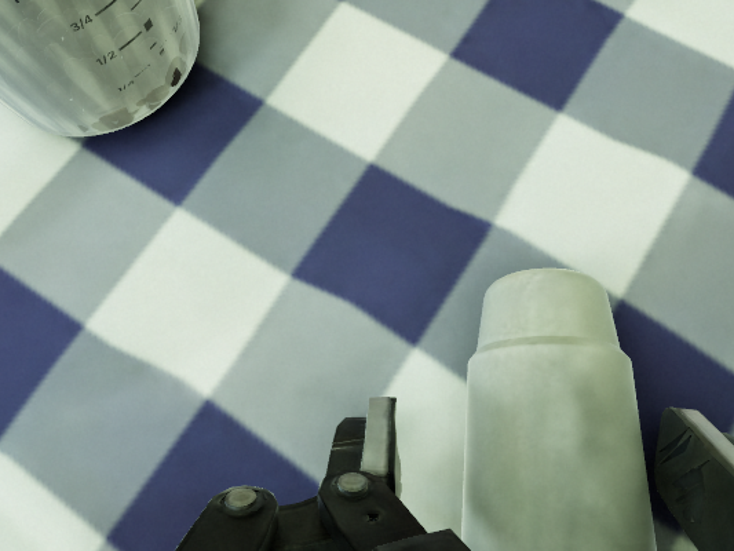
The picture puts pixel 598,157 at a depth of 198 mm.
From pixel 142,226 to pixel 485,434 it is 118 mm.
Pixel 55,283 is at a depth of 193 mm.
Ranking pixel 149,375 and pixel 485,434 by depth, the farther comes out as pixel 149,375.
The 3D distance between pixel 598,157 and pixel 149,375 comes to 145 mm.
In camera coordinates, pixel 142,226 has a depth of 198 mm.
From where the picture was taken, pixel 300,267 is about 192 mm away.
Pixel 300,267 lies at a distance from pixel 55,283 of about 72 mm.
